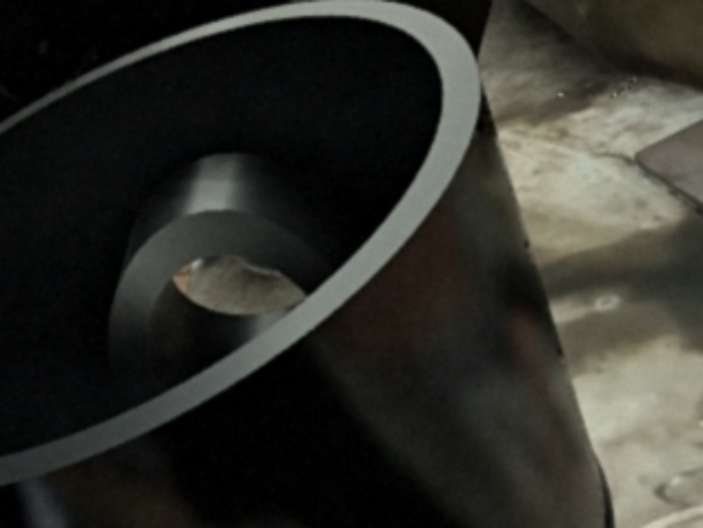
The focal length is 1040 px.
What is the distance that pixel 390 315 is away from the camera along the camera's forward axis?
0.108 m

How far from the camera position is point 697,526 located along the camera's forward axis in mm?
375

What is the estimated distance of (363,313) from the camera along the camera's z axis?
10.5 centimetres

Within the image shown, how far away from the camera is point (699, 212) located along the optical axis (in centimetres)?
50.8

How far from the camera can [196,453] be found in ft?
0.328

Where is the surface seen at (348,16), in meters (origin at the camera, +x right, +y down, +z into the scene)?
(-0.001, -0.036, 0.161)

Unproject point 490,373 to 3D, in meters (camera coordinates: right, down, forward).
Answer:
(0.016, 0.013, 0.123)

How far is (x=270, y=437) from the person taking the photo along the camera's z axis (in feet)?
0.337

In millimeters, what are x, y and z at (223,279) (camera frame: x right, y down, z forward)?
(-76, 10, 605)

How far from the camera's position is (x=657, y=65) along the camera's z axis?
1.950 feet

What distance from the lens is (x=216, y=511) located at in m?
0.104

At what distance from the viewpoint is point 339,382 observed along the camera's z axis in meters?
0.105
